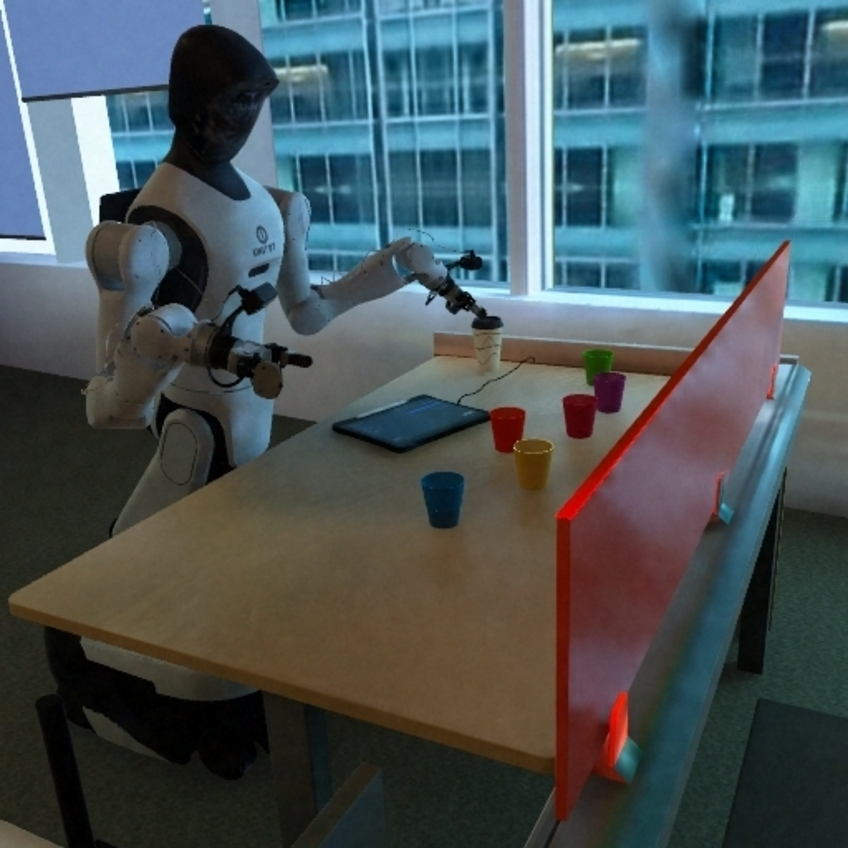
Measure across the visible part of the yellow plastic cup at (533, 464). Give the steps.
Actual size ≈ 6.6 cm
Edge pixels: (515, 464), (549, 464)
Size in pixels = 549 - 515 = 34 px
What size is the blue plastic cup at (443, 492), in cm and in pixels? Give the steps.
Actual size ≈ 10.7 cm
Edge pixels: (443, 472), (443, 528)
Size in pixels = 528 - 472 = 56 px
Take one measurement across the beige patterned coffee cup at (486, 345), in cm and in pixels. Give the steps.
Actual size ≈ 12.6 cm
Edge pixels: (486, 330), (486, 372)
Size in pixels = 372 - 330 = 42 px
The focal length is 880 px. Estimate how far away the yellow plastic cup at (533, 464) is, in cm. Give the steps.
Distance = focal length * actual size / size in pixels = 880 * 6.6 / 34 = 170.8 cm
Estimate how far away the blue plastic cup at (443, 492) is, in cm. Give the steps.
Distance = focal length * actual size / size in pixels = 880 * 10.7 / 56 = 168.1 cm
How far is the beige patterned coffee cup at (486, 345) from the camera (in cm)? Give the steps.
Distance = focal length * actual size / size in pixels = 880 * 12.6 / 42 = 264.0 cm
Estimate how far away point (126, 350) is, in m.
1.487
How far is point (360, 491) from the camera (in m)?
1.765
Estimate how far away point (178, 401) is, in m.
1.935
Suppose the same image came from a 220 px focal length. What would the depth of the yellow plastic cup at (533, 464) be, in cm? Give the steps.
Distance = focal length * actual size / size in pixels = 220 * 6.6 / 34 = 42.7 cm
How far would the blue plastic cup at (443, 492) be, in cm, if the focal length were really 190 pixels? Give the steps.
Distance = focal length * actual size / size in pixels = 190 * 10.7 / 56 = 36.3 cm
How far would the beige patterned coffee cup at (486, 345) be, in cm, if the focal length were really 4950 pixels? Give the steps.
Distance = focal length * actual size / size in pixels = 4950 * 12.6 / 42 = 1485.0 cm
